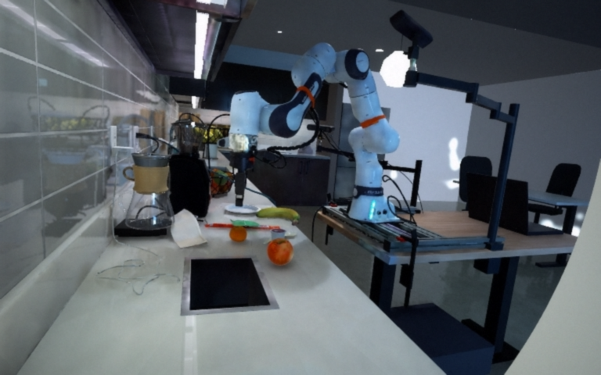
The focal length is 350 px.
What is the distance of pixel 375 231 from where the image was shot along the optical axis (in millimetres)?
1299

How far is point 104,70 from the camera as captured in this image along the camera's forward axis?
906 millimetres

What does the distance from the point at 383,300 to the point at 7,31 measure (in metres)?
1.513

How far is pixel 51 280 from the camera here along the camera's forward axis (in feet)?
1.828

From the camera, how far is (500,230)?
163.0 centimetres

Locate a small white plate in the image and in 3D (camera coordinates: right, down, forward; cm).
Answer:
(253, 209), at (-20.4, 9.6, 148.5)

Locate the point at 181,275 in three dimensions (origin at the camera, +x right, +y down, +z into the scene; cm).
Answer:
(-27.3, 20.1, 78.8)

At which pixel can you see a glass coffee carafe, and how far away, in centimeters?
(142,214), 99.2 centimeters

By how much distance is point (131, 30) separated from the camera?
116.3 centimetres

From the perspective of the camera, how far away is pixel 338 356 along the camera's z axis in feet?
1.782

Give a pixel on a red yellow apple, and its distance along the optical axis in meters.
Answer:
(282,248), 0.867 meters

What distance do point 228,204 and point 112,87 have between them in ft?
2.314

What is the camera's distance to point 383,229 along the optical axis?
1339mm

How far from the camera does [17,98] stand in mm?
462

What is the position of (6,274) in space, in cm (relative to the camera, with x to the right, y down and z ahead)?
(-38.1, 11.3, 44.7)

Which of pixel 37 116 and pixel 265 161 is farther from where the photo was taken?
pixel 265 161

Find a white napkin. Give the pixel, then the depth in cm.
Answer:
[181,231], 104.1 cm

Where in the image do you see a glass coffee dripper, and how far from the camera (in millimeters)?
(156, 178), 1003 millimeters

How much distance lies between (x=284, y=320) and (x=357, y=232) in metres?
0.792

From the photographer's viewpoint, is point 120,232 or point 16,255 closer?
point 16,255

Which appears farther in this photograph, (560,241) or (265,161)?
(560,241)

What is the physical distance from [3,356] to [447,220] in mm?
1737

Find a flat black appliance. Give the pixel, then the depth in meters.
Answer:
(119, 231), 0.995 meters
